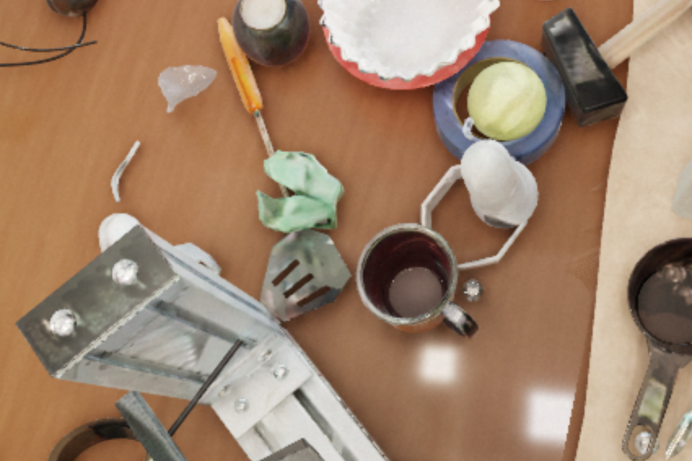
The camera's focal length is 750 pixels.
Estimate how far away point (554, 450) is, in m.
0.590
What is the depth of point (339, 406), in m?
0.579
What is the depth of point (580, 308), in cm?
61.6
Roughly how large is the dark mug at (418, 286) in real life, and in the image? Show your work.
Physical span: about 7.1 cm
Edges: (364, 305), (457, 274)
Span in the image = sqrt((457 - 364)^2 + (305 - 274)^2) = 98 px
